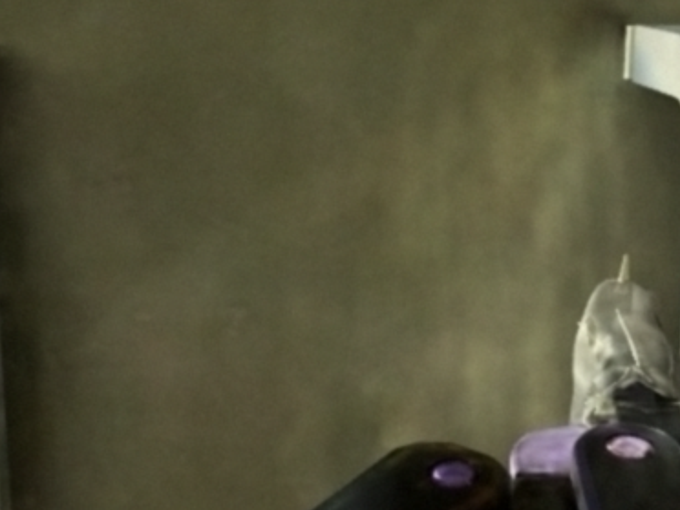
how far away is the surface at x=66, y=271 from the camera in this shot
17.0 centimetres
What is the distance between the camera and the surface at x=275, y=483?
17.8 centimetres
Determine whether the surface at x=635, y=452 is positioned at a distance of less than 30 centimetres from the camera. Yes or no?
Yes
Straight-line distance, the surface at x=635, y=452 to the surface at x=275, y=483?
6.7 centimetres
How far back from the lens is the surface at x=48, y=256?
16.9 centimetres
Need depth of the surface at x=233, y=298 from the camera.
17.2 centimetres
